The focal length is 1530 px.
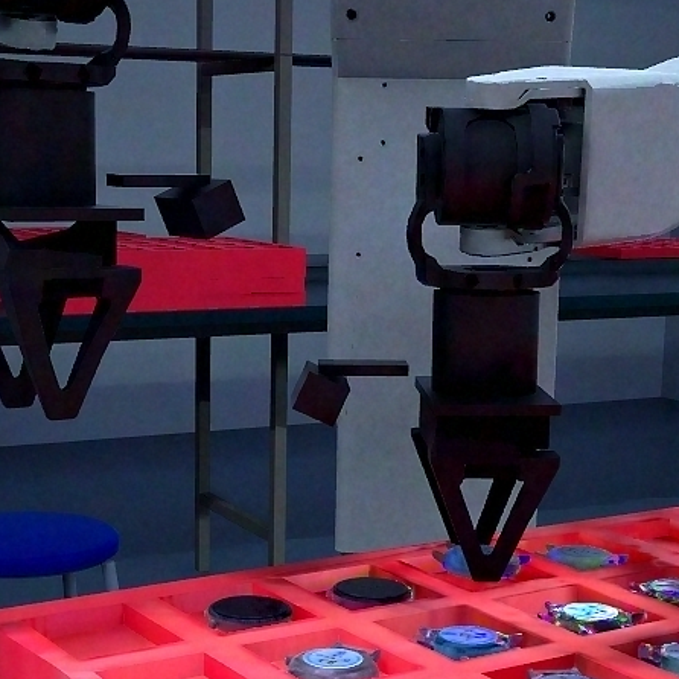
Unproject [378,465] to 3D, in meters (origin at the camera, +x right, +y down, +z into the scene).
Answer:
(0.032, 0.103, 1.251)

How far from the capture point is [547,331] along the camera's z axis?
1.23m

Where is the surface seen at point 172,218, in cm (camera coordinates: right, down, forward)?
(-8.5, -6.2, 78.7)

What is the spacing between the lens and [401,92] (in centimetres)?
121.2

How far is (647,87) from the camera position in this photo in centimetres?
84.0

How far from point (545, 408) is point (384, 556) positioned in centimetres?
14.4

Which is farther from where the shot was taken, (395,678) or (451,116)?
(451,116)

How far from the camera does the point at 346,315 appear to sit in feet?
4.06

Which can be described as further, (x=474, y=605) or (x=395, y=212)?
(x=395, y=212)

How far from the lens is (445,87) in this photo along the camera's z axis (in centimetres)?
120.9

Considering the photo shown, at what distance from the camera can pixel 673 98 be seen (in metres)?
0.86

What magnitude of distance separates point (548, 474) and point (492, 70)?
48.9 cm

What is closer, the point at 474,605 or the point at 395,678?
the point at 395,678

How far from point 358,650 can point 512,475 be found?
0.15m

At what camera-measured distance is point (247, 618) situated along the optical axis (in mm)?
749

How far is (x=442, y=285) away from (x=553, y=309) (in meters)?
0.43

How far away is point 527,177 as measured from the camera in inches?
30.93

